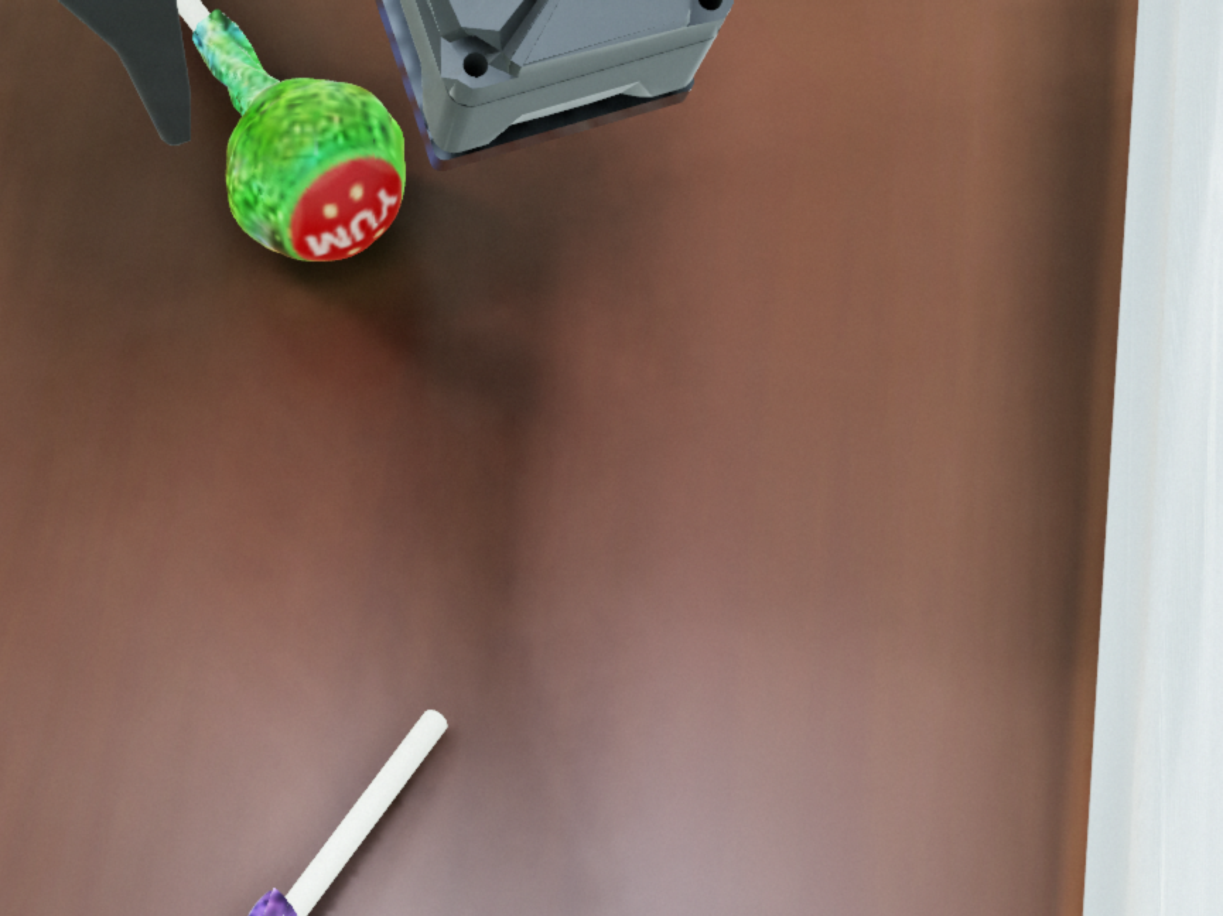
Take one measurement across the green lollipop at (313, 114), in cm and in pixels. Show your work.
Actual span: about 2.1 cm
Edge pixels: (230, 137), (377, 98)
Apparent span = sqrt((377 - 230)^2 + (137 - 98)^2) = 152 px
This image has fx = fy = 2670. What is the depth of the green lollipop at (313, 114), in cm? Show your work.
Depth = focal length * actual span / apparent span = 2670 * 2.1 / 152 = 36.9 cm
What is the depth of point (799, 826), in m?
0.351
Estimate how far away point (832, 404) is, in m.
0.379
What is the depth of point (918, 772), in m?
0.355
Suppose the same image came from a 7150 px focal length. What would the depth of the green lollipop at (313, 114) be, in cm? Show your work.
Depth = focal length * actual span / apparent span = 7150 * 2.1 / 152 = 98.8 cm
